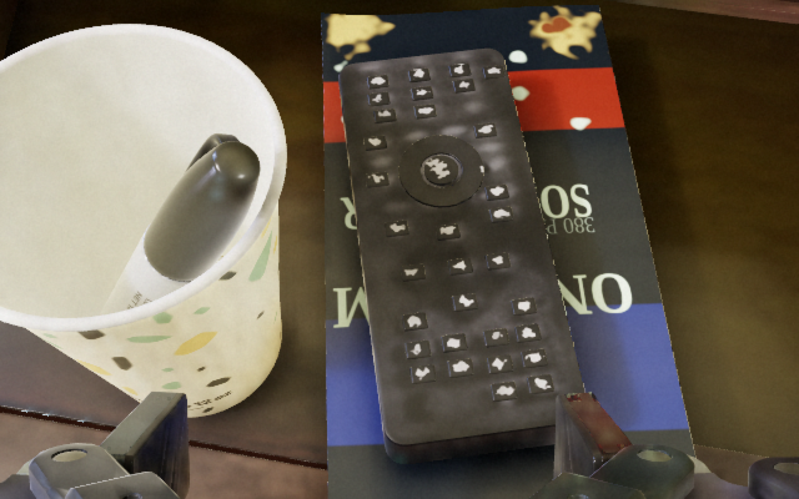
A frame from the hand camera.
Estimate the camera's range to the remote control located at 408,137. 28.7 cm
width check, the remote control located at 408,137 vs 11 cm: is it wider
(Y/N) N
